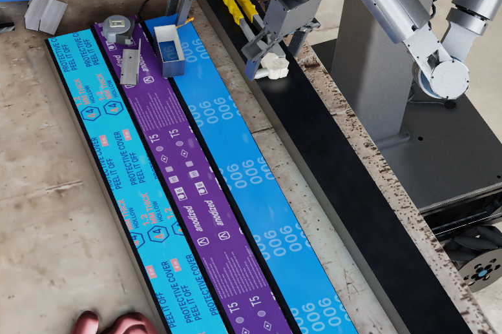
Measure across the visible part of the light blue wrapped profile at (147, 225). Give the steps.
Physical size: about 10.3 cm
Endpoints: (120, 238), (175, 213)
Size in pixels = sqrt((175 - 120)^2 + (238 - 213)^2) = 60 px
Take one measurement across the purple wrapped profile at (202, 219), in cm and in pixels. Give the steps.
Physical size: about 9.8 cm
Endpoints: (182, 230), (230, 206)
Size in pixels = sqrt((230 - 182)^2 + (230 - 206)^2) = 54 px
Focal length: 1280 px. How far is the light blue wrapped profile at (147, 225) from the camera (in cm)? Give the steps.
Depth = focal length * physical size / size in pixels = 1280 * 10.3 / 60 = 219.7 cm
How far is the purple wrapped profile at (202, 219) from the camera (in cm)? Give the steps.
Depth = focal length * physical size / size in pixels = 1280 * 9.8 / 54 = 232.3 cm
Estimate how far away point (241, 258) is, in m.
2.163
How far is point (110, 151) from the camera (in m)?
2.302
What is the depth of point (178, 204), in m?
2.232
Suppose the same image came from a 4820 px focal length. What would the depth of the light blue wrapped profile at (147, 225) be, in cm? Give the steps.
Depth = focal length * physical size / size in pixels = 4820 * 10.3 / 60 = 827.4 cm
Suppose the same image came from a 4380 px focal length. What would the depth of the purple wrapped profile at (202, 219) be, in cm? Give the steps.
Depth = focal length * physical size / size in pixels = 4380 * 9.8 / 54 = 794.9 cm
